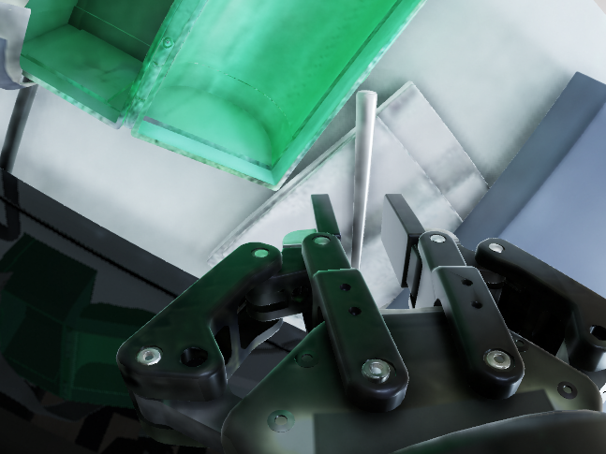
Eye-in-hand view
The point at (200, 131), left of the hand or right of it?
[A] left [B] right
A
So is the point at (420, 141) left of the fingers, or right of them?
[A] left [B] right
B
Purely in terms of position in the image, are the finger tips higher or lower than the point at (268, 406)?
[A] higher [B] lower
A
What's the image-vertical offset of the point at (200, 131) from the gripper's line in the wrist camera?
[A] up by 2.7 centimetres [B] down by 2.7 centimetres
A
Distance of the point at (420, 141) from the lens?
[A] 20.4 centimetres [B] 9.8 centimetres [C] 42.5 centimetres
A
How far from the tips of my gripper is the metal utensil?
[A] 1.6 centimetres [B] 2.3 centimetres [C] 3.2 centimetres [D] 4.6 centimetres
D
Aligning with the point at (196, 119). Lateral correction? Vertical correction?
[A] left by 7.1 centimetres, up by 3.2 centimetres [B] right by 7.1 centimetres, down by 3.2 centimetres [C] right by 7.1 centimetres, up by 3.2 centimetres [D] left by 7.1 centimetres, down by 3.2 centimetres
A
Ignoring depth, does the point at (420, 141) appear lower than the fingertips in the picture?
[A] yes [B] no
B
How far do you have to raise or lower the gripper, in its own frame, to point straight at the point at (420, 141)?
up by 1.9 centimetres
